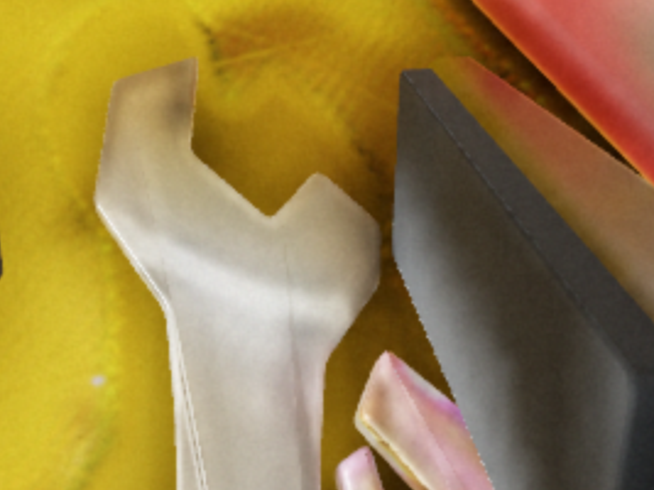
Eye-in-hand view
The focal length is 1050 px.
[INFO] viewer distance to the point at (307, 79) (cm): 12.6
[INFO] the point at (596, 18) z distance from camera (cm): 11.3
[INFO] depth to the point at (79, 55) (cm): 12.3
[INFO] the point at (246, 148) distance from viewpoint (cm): 12.3
